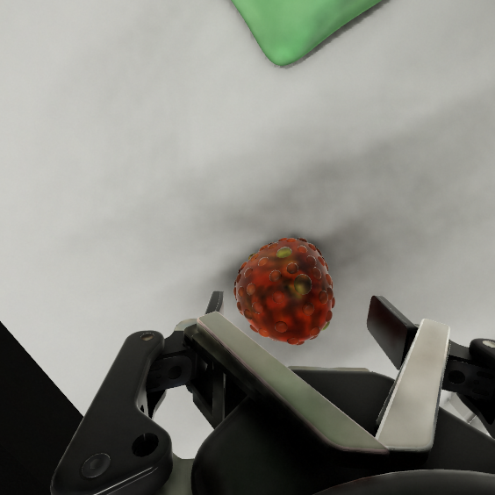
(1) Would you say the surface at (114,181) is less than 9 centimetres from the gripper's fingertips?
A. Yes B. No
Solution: B
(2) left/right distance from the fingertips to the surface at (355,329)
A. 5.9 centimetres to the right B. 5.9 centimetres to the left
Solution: A
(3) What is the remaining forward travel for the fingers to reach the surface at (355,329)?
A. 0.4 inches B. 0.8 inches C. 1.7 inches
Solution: C
